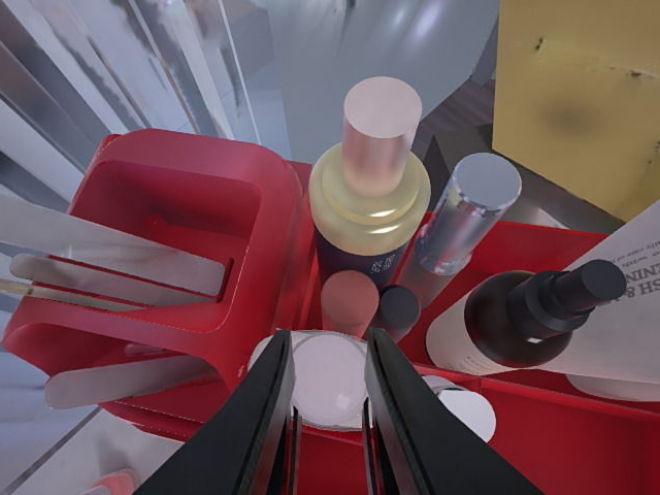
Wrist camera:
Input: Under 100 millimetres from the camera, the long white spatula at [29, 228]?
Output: No
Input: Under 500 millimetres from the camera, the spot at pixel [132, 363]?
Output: Yes
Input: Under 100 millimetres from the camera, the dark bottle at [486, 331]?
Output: No
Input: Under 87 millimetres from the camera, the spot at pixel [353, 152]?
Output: No
